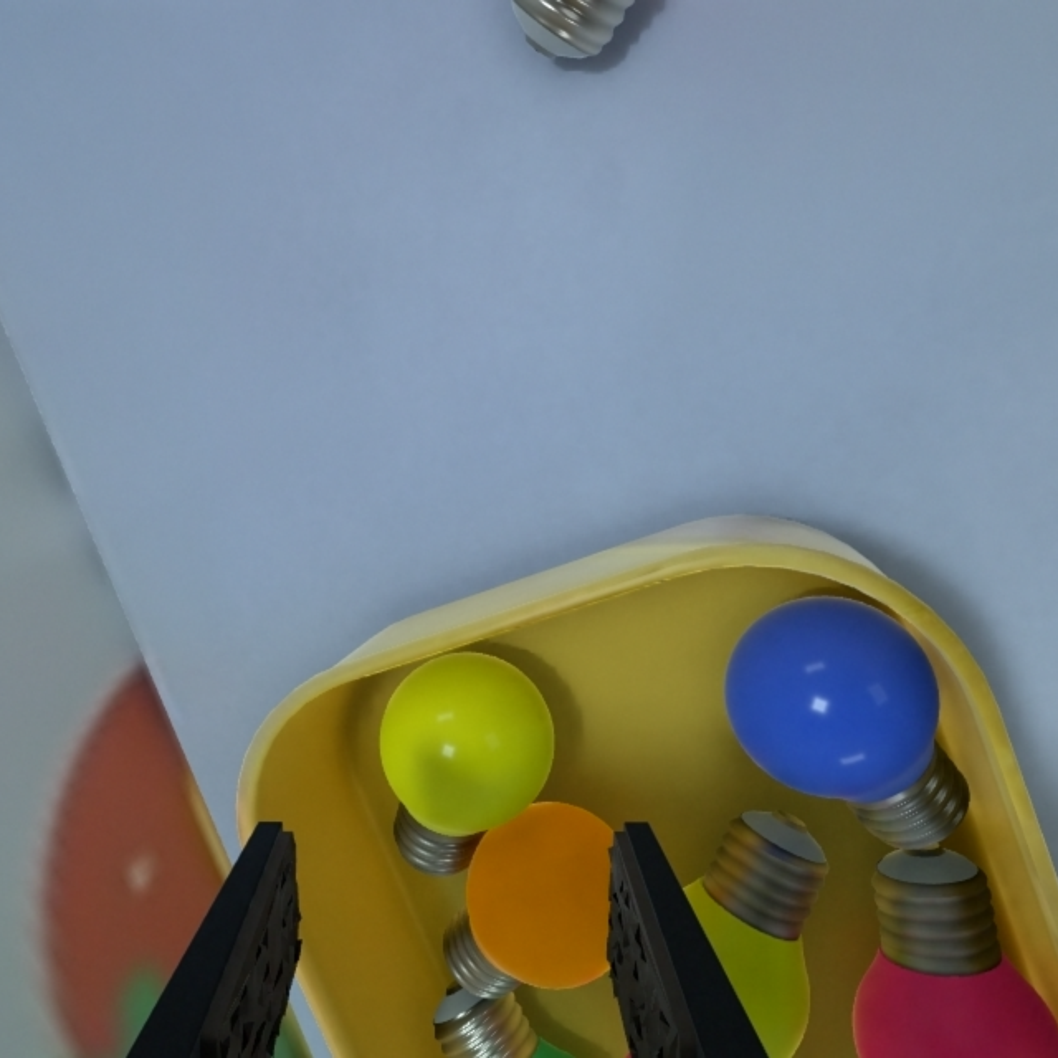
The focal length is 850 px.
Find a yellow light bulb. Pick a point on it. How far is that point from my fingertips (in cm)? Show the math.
Where the fingertips would meet: pixel (453, 894), depth ~ 14.4 cm
Yellow light bulb: pixel (443, 767), depth ~ 19.3 cm
Forward = object depth - fingertip depth = 19.3 - 14.4 = 4.9 cm
Right of the fingertips ~ -0.3 cm
Down from the fingertips ~ -0.8 cm
Distance = sqrt(forward**2 + right**2 + down**2) = sqrt(4.9**2 + (-0.3)**2 + (-0.8)**2) = 5.0 cm
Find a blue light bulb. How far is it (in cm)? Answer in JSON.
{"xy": [810, 719], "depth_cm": 17.0}
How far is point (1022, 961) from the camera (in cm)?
20.7
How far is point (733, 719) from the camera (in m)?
0.187
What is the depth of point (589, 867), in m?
0.200
